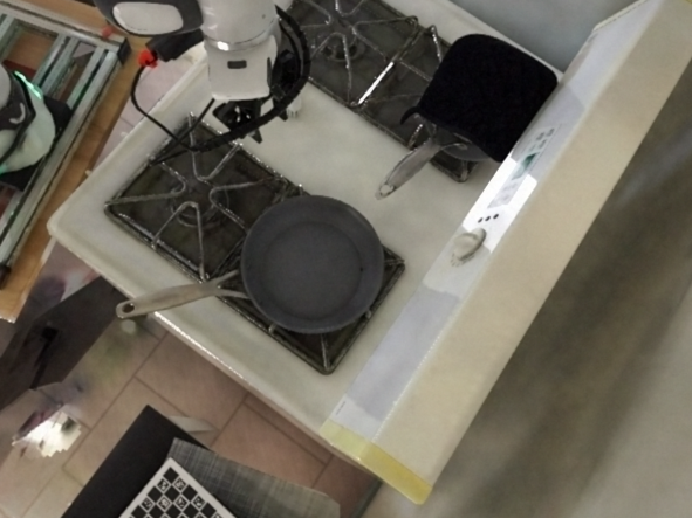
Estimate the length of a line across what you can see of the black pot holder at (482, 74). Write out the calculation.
True size ≈ 16.3 cm
Opposite edges: (436, 69), (525, 130)
Size in pixels = √((525 − 436)² + (130 − 69)²) = 108 px
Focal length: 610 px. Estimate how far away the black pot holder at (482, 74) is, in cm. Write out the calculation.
Distance = focal length × true size / size in pixels = 610 × 16.3 / 108 = 92.1 cm
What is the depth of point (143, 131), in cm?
99.2
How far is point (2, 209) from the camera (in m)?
1.057
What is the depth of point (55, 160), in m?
1.049
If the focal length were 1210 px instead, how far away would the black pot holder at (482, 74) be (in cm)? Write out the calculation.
Distance = focal length × true size / size in pixels = 1210 × 16.3 / 108 = 182.6 cm
